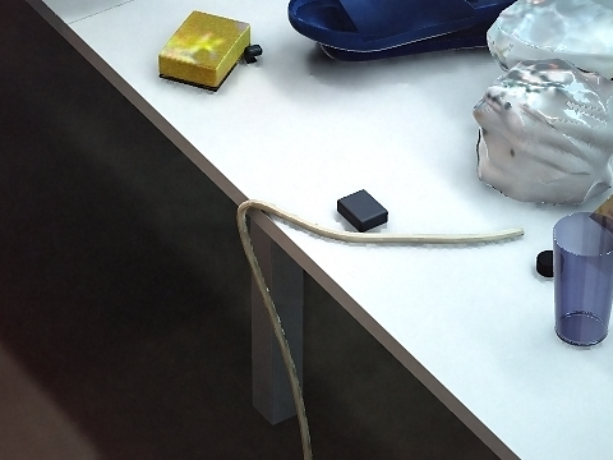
I'd like to know the distance between the point at x=13, y=36 and the yellow block seen at x=203, y=41.
A) 5 ft
B) 9 ft
=> A
Estimate the distance that separates the translucent cup seen at x=576, y=280 and the black adapter seen at x=349, y=206. I need it in feet. Roughly is fine.
=> 1 ft
Is the translucent cup seen at x=576, y=280 more distant from the camera than 14 ft?
A) Yes
B) No
=> B
How far from the camera would you say the yellow block seen at x=203, y=41 is?
A) 6 ft
B) 12 ft
C) 3 ft
D) 27 ft
=> B
Pick the farther one: the point at x=272, y=242 or the translucent plastic bag seen at x=548, y=147.
A) the point at x=272, y=242
B) the translucent plastic bag seen at x=548, y=147
=> A
